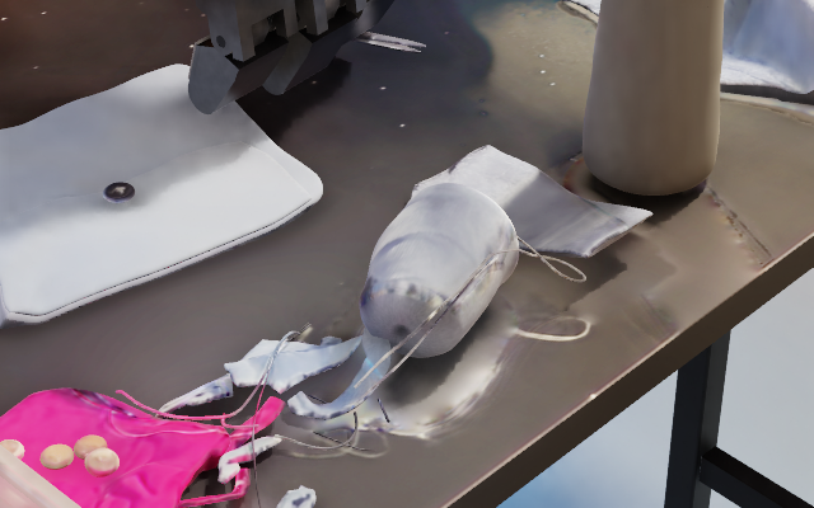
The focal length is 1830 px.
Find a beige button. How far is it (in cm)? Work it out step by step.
Location: (102, 459)
Opposite edges: (90, 473), (113, 451)
Size in pixels = √((113 - 90)² + (473 - 451)²) = 32 px
Physical size ≈ 1.1 cm
Depth = focal length × physical size / size in pixels = 1830 × 1.1 / 32 = 62.9 cm
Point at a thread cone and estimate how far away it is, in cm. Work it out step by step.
Location: (660, 73)
Opposite edges: (587, 94), (719, 99)
Size in pixels = √((719 - 587)² + (99 - 94)²) = 132 px
Physical size ≈ 5.0 cm
Depth = focal length × physical size / size in pixels = 1830 × 5.0 / 132 = 69.3 cm
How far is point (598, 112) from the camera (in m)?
0.706
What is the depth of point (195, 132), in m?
0.754
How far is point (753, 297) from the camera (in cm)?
68.7
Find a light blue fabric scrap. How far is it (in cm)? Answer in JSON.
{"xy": [307, 360], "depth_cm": 63.6}
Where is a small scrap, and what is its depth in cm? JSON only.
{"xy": [223, 384], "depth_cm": 63.2}
